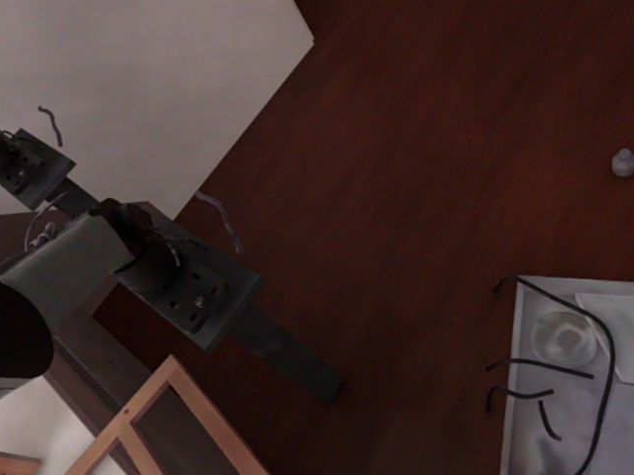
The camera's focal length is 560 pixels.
front-most of the spot at pixel column 37, row 461, the black cord at pixel column 592, row 450 = The spot at pixel column 37, row 461
viewer distance to the spot at pixel column 519, row 416 = 889 mm
range the spot at pixel column 530, row 302 to the black cord at pixel column 592, row 450 = 267 mm
sensor-to-spot at pixel column 17, row 301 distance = 337 mm
